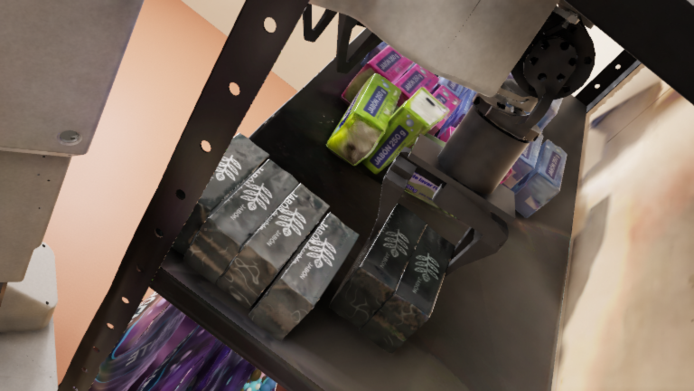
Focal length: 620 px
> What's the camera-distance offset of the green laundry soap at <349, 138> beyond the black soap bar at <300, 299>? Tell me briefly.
Close to 0.215 m.
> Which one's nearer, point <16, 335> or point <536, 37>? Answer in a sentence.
Point <536, 37> sits closer.
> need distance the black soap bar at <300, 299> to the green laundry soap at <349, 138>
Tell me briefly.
Around 0.262 m, point to point.
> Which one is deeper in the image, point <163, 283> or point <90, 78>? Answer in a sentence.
The more distant is point <90, 78>.
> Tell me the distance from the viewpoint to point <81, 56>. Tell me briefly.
About 0.744 m.
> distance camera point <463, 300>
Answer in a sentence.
It's roughly 0.669 m from the lens.
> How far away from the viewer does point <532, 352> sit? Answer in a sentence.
It's about 0.676 m away.
